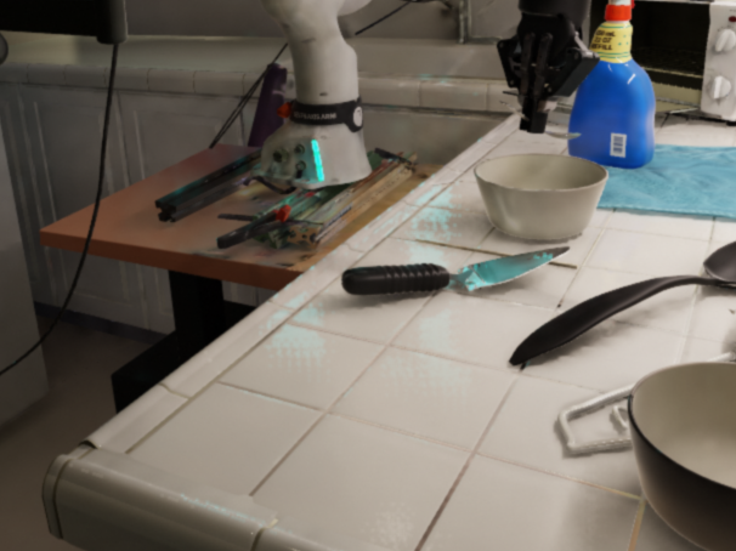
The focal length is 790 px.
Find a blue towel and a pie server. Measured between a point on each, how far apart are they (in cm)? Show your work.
Blue towel: pixel (691, 170), depth ≈ 105.9 cm
Pie server: pixel (377, 282), depth ≈ 73.4 cm
Offset across the image ≈ 45.3 cm
Depth offset = 105.9 - 73.4 = 32.5 cm
Straight-line distance = √(offset across the image² + depth offset²) = √(45.3² + 32.5²) = 55.8 cm
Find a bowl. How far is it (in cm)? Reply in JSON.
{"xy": [728, 448], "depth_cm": 50.5}
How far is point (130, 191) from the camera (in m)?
1.615
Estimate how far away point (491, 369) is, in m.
0.629
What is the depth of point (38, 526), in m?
1.823
